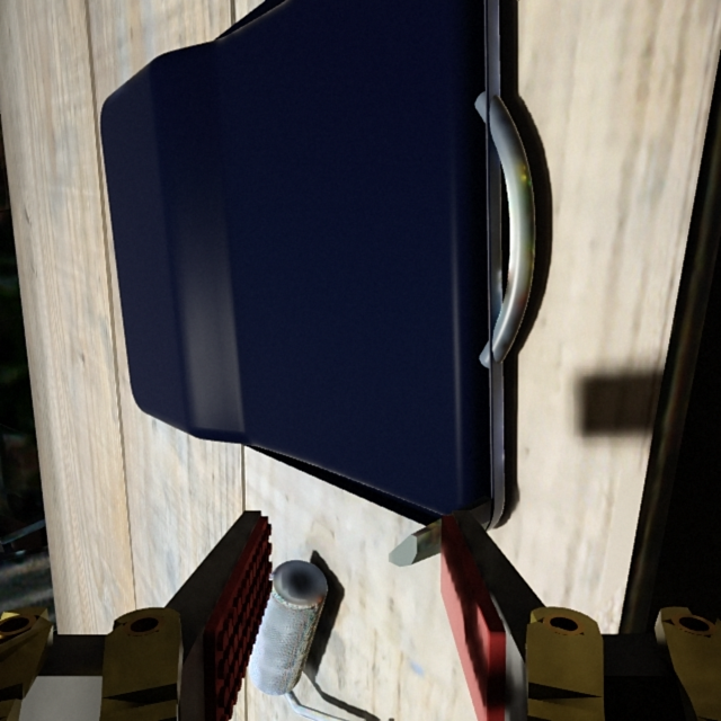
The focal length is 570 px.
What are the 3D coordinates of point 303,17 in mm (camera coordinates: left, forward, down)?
(26, 261, -156)

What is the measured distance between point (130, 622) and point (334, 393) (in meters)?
0.201

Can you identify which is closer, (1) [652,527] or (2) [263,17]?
(1) [652,527]

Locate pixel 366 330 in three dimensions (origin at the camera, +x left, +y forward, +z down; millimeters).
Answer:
(-3, 261, -14)

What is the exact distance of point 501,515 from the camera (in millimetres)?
239

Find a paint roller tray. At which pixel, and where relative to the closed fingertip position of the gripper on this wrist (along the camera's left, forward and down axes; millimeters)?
[343, 349], offset (7, 124, -56)

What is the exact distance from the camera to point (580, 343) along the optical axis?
20.1cm

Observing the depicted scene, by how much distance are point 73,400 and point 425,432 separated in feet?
2.247

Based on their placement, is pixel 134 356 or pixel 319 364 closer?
pixel 319 364

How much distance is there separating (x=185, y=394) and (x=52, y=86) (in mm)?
515

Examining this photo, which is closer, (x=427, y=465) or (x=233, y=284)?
(x=427, y=465)

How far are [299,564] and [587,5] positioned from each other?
30.8 centimetres

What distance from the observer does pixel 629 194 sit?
18.1cm

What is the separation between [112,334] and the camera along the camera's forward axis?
61.7 cm

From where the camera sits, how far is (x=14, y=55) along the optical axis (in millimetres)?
830

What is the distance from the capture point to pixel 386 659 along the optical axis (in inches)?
12.42

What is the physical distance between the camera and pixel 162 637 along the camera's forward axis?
0.083m

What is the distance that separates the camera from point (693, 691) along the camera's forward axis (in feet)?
0.236
